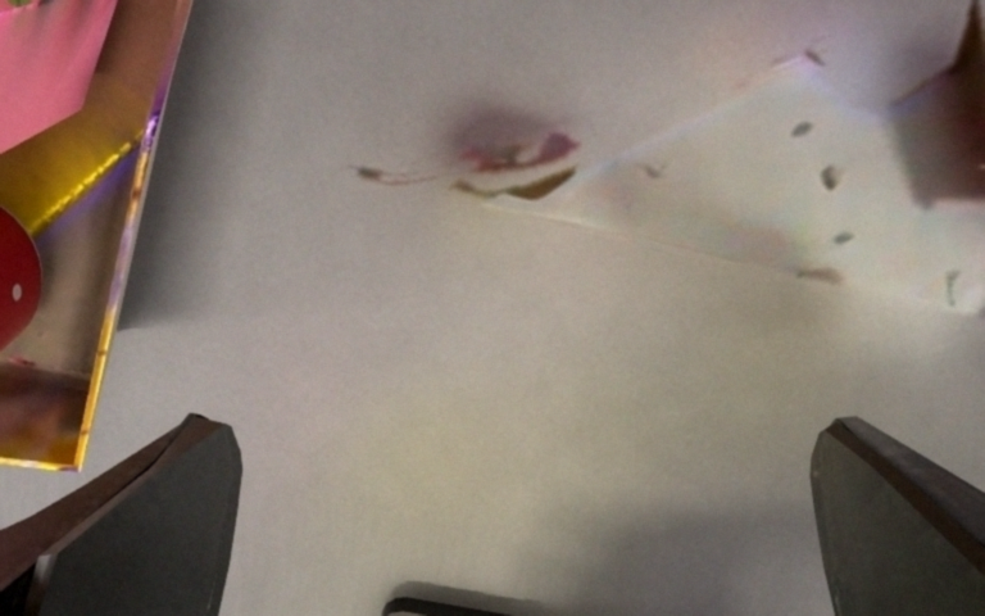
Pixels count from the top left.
How far are the gripper fingertips from the surface at (x=110, y=117)? Answer in centimetres. Round it. Number only. Answer: 27
Distance the end effector must still advance to draw even with the surface at (x=76, y=250)? Answer in centimetres. Round it. Number only. Answer: 18
Robot, how far are your fingertips from the surface at (x=118, y=127)? Answer in centimetres. Round it. Number only. Answer: 27
